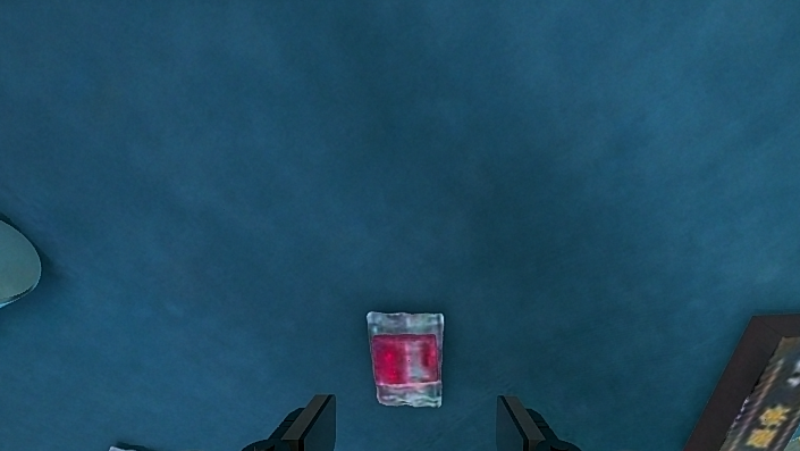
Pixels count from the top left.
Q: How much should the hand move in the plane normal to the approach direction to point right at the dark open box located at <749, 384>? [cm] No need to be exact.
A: In the tool frame, pointing the fingers straight at the dark open box located at <749, 384> calls for a shift of 19 centimetres right and 1 centimetre down.
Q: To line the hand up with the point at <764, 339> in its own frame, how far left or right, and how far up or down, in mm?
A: In the gripper's frame, pointing the fingers straight at the point at <764, 339> calls for a shift of 191 millimetres right and 16 millimetres up.
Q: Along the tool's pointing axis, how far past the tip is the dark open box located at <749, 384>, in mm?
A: 65 millimetres.
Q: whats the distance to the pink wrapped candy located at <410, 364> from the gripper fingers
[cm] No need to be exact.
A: About 7 centimetres from the pink wrapped candy located at <410, 364>.
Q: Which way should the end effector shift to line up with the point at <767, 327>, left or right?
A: right
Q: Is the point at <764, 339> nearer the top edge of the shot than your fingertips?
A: Yes.
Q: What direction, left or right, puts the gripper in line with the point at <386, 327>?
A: Going by the photo, left.
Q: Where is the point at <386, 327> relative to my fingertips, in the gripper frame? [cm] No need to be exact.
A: In the end effector's own frame, reaching the point at <386, 327> takes a move of 2 centimetres left, 2 centimetres up and 7 centimetres forward.
